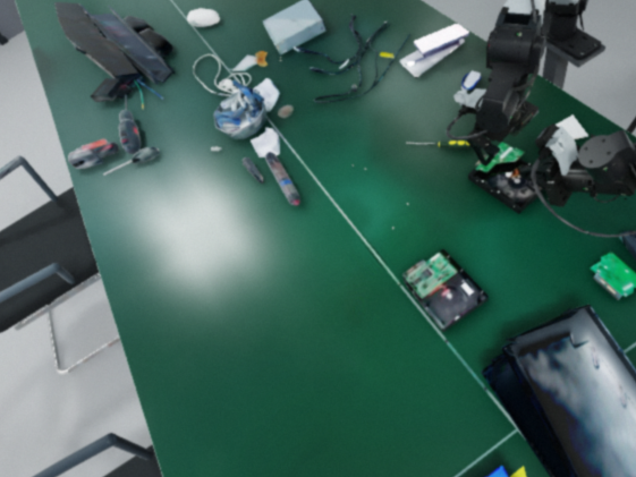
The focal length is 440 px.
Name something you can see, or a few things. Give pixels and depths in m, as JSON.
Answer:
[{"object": "hard drive", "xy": [494, 181], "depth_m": 0.940}, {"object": "black tray", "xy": [574, 360], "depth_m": 0.669}, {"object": "grey metal case", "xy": [287, 28], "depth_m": 1.429}]

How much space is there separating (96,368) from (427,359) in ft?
5.502

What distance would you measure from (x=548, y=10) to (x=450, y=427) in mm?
956

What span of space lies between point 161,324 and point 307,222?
0.413 meters

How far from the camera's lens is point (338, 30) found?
1.416m

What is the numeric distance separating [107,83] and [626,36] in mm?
2217

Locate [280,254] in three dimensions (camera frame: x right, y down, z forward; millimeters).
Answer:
(-85, 38, 1051)

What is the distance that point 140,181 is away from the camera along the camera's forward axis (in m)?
1.337

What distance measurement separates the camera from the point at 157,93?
4.974 feet

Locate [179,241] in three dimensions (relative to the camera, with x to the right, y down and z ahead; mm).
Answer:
(-349, 11, 1171)

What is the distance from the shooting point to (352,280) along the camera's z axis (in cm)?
95.6

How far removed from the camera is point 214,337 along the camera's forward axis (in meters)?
0.994

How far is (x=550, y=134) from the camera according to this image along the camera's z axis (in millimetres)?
754

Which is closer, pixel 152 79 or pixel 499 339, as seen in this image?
pixel 499 339

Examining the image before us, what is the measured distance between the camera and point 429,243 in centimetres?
94.2

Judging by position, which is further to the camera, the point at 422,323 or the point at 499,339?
the point at 422,323

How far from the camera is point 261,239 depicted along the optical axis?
1.091m

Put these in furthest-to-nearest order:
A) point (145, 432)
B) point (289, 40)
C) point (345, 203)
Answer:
1. point (145, 432)
2. point (289, 40)
3. point (345, 203)
